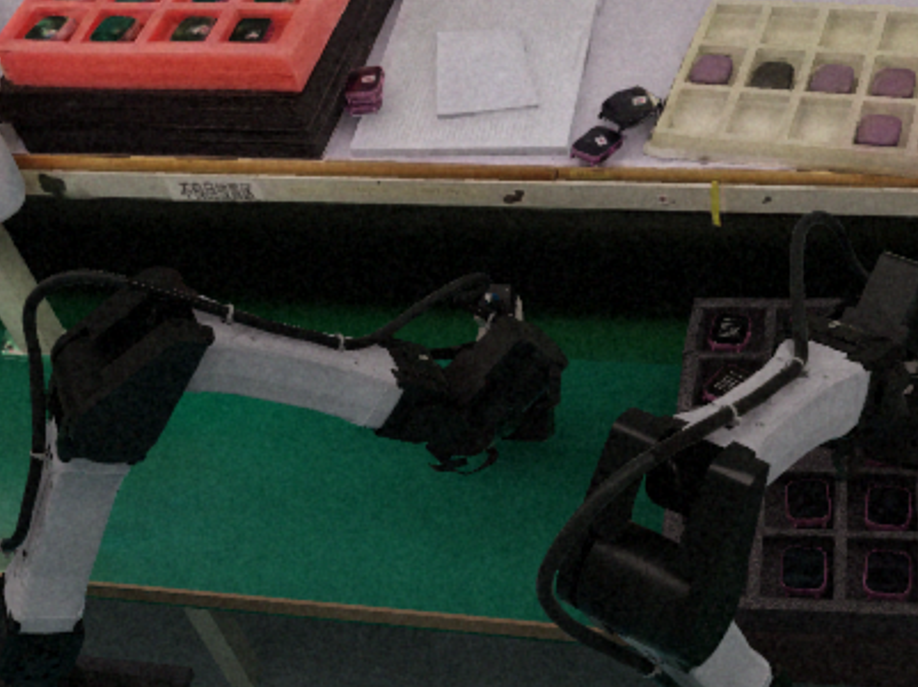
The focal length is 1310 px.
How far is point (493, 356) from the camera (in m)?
1.110
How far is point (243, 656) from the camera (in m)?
2.035
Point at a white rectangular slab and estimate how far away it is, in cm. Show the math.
Pixel: (477, 56)
Endpoints: (437, 76), (528, 69)
Apparent size = √((528 − 437)² + (76 − 69)²) = 91 px
True size ≈ 9.1 cm
Depth = focal length × true size ÷ apparent size = 1310 × 9.1 ÷ 91 = 131.0 cm
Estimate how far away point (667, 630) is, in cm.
73.3
